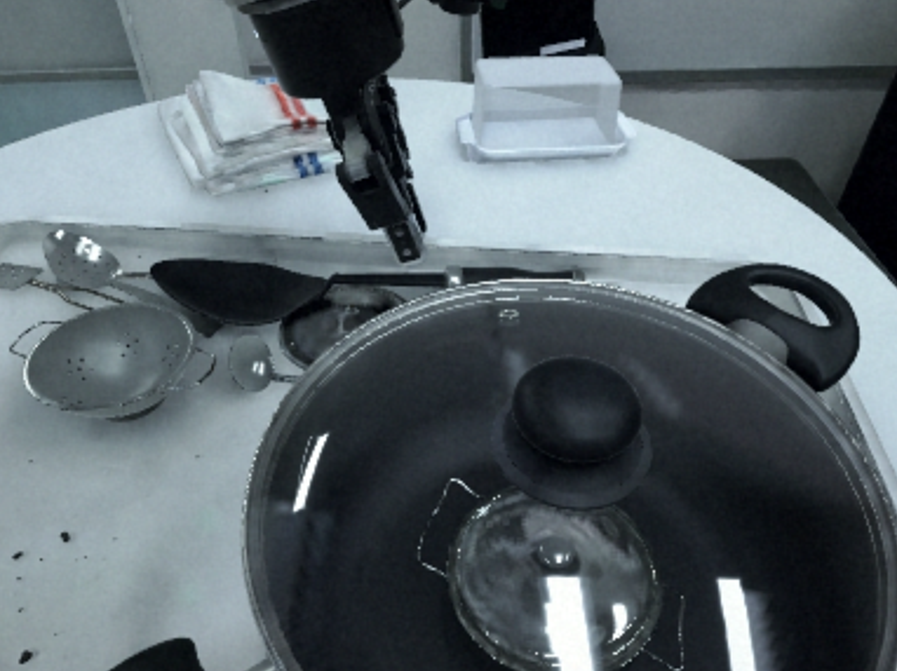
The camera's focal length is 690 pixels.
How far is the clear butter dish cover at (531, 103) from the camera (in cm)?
66.6
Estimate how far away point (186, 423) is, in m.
0.43
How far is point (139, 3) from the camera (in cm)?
105.9
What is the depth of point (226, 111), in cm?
65.8
